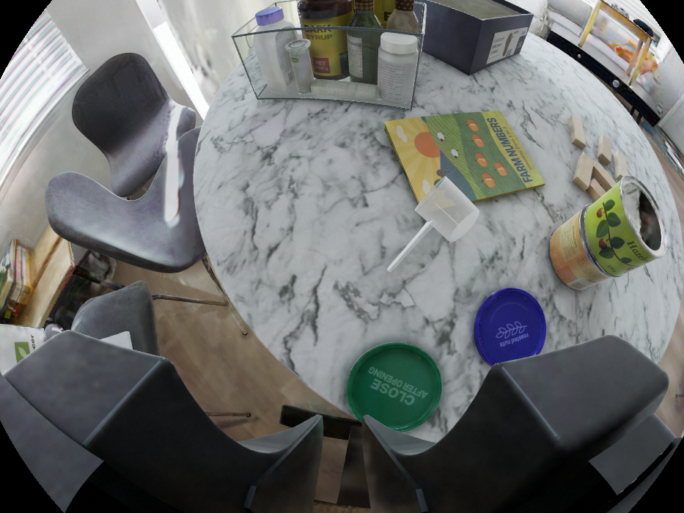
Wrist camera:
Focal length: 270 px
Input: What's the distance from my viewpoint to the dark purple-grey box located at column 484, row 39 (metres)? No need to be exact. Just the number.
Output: 0.29
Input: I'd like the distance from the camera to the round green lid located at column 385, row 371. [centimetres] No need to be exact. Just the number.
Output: 22
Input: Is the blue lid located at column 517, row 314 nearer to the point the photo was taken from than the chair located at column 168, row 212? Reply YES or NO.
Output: YES
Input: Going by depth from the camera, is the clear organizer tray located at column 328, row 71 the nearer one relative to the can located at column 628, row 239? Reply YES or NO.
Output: NO
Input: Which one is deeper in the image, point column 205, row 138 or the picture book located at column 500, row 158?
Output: point column 205, row 138
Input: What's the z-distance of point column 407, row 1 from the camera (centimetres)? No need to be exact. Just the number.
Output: 22
